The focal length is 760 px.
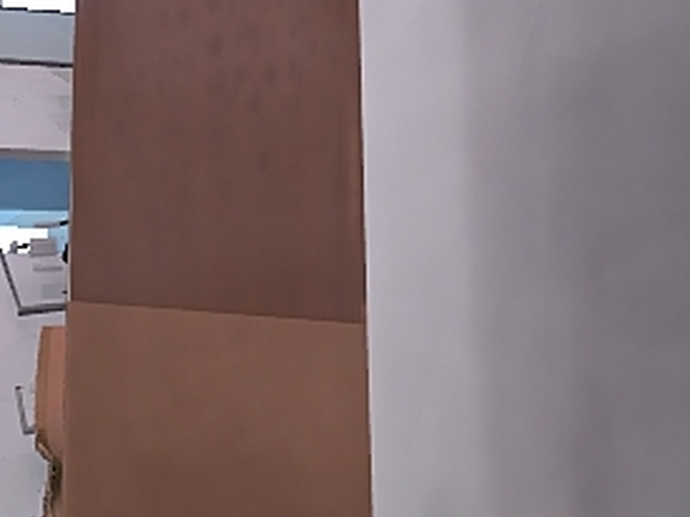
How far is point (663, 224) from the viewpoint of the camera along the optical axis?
0.792 ft

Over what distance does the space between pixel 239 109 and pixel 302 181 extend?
1.6cm

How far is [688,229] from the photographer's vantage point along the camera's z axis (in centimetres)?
23.2

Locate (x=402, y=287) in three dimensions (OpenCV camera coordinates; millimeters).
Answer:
(28, 14, 418)

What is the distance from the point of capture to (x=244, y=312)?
12.2cm

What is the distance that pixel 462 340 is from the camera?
14.05 inches

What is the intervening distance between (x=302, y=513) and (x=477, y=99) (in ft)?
0.836

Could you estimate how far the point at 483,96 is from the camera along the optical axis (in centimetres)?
33.7

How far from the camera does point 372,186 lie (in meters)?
0.458

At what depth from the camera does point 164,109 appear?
12.2cm

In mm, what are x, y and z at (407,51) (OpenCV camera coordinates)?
(32, -112, 410)

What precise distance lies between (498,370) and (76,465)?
0.772ft

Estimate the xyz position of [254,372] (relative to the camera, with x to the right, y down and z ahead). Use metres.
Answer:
(-0.015, 0.018, 0.121)

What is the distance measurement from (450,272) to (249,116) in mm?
254

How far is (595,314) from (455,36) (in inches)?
6.09

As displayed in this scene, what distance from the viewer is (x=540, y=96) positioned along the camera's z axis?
0.976ft

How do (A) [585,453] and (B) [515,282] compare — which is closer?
(A) [585,453]

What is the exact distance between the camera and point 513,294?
318 millimetres

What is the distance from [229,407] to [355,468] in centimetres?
2.1
